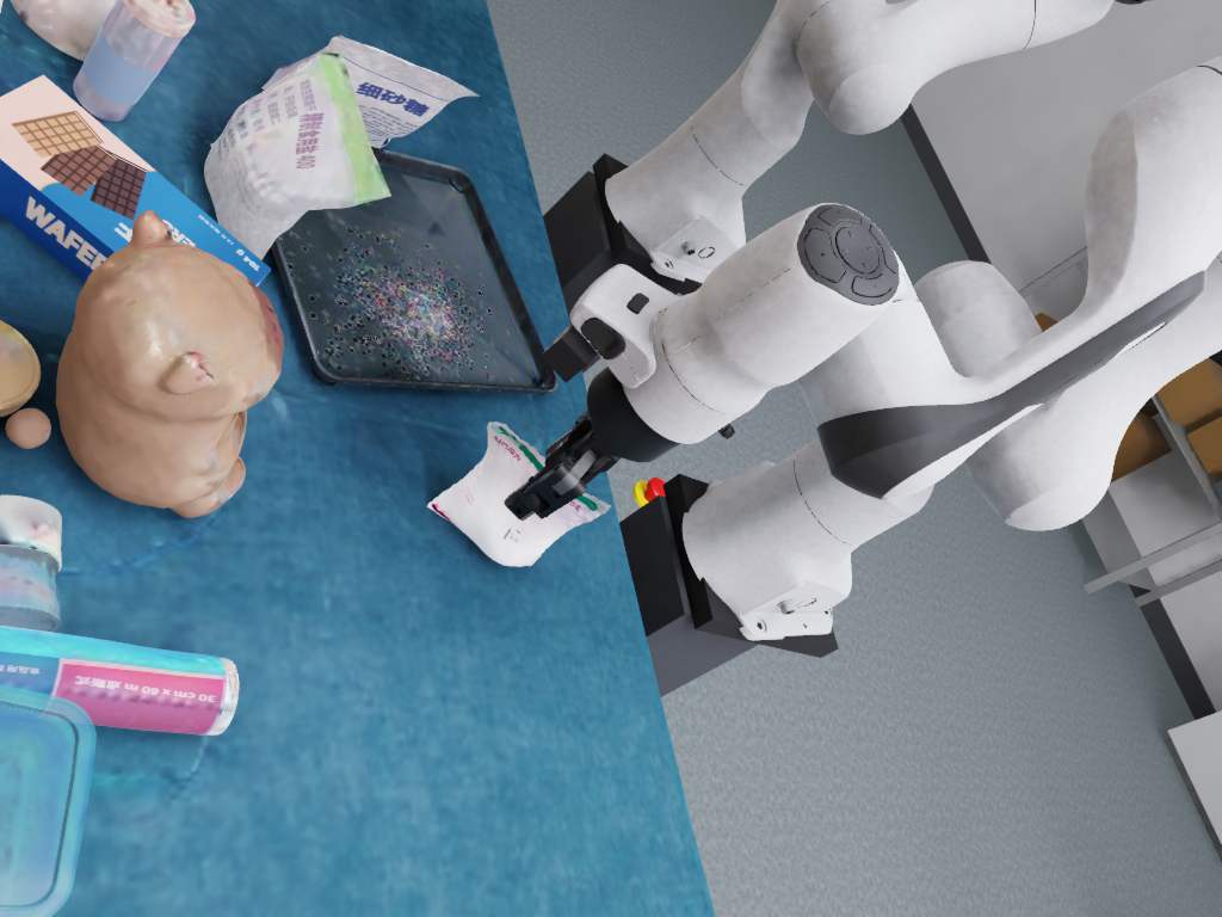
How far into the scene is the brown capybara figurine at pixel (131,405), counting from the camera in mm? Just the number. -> 630
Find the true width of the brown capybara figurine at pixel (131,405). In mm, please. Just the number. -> 122
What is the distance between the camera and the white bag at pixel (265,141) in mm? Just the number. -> 891
